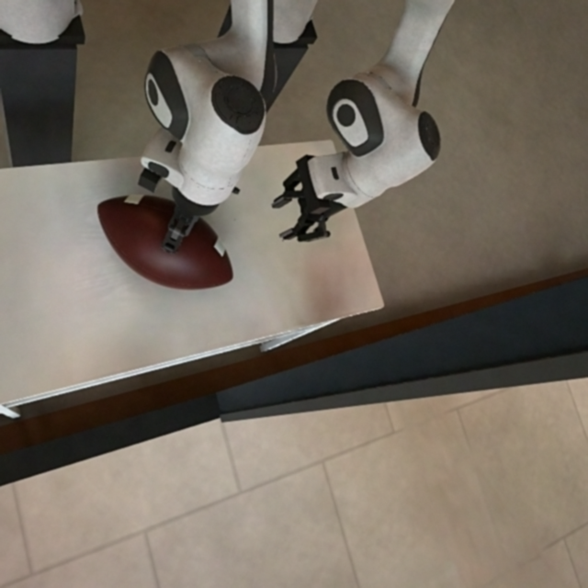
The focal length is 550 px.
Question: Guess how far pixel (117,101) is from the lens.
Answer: The camera is 1.89m from pixel (117,101).

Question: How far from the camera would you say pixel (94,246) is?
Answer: Roughly 1.02m from the viewpoint.

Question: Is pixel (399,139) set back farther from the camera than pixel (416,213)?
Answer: No.

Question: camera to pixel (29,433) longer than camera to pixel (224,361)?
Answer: No.

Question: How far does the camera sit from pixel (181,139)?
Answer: Around 0.72m.

